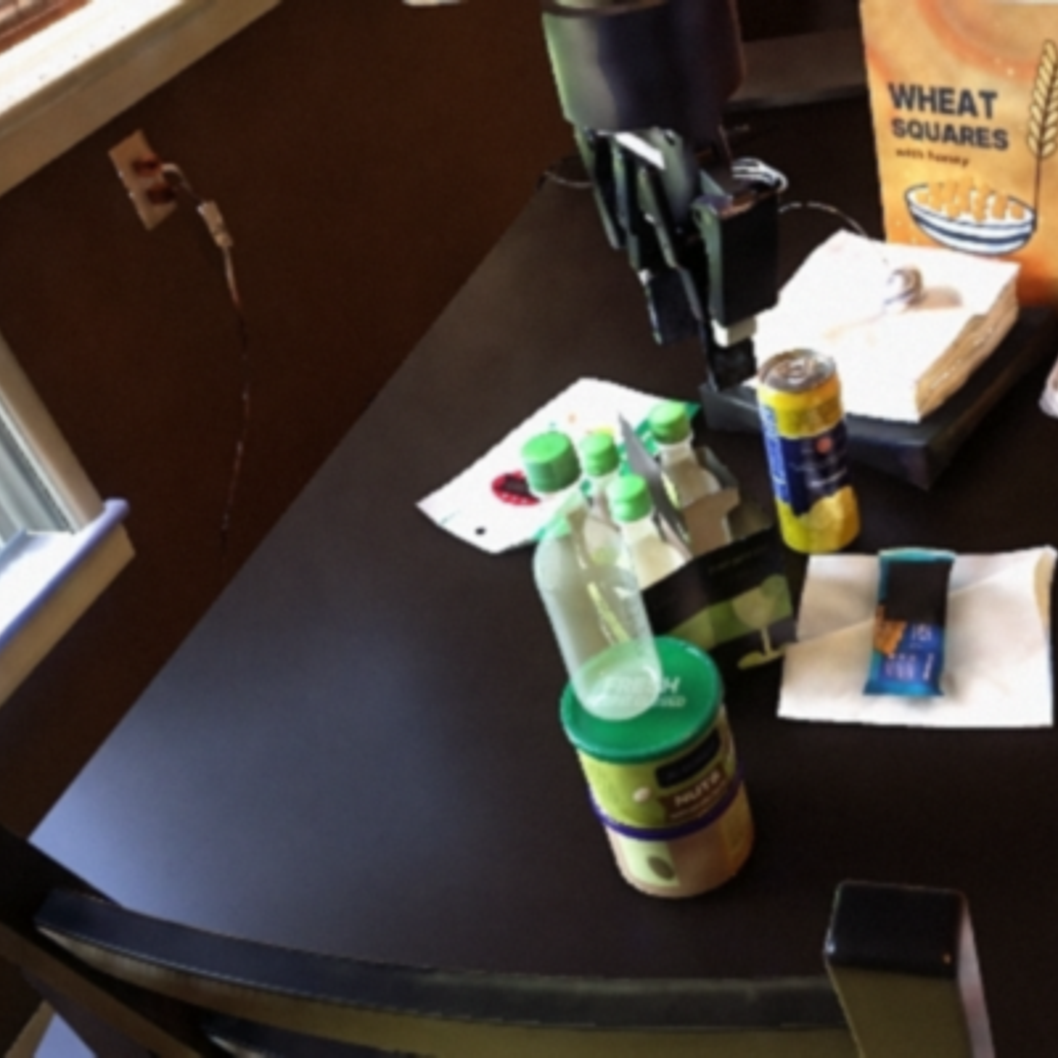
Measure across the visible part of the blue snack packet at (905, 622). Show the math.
True size ≈ 4.5 cm
Edges: (875, 620), (946, 625)
Size in pixels = sqrt((946 - 875)^2 + (625 - 620)^2) = 71 px
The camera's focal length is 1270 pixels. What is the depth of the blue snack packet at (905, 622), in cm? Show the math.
Depth = focal length * true size / size in pixels = 1270 * 4.5 / 71 = 80.5 cm
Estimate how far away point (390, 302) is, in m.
2.270
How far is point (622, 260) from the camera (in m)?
1.378
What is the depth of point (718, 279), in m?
0.500
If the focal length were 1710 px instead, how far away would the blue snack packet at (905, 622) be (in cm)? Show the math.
Depth = focal length * true size / size in pixels = 1710 * 4.5 / 71 = 108.4 cm
